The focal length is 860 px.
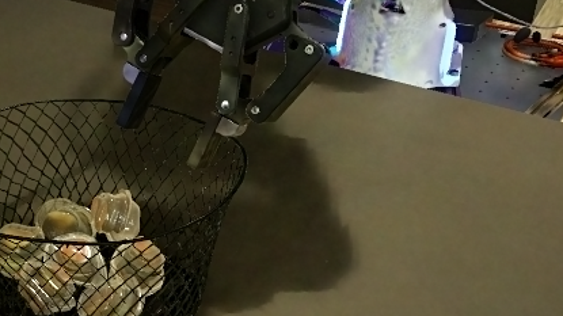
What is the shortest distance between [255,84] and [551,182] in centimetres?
33.8

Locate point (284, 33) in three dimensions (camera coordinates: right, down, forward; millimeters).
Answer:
(2, -74, 509)

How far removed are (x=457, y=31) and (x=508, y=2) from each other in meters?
0.195

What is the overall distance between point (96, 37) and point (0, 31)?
0.371ft

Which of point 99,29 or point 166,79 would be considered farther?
point 99,29

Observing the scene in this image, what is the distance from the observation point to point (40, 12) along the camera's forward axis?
3.612 feet

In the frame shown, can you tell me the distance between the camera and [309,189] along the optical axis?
0.772m

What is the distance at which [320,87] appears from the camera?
3.188ft

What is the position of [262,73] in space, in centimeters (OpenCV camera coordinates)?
(-2.2, -9.7, 99.1)

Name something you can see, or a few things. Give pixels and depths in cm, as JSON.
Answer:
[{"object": "black wire basket", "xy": [194, 303], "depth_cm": 59.1}, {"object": "orange cord", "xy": [554, 48], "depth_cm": 137.7}, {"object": "small plastic container", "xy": [126, 223], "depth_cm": 62.6}]

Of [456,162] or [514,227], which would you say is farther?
[456,162]

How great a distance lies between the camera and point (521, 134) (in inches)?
35.76

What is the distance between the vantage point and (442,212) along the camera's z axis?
757 mm

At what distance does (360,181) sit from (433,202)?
7.1 cm

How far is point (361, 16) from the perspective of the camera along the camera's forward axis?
113.7cm

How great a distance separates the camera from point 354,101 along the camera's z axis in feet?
3.108

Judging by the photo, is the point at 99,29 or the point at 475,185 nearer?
the point at 475,185

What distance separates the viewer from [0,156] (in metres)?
0.777
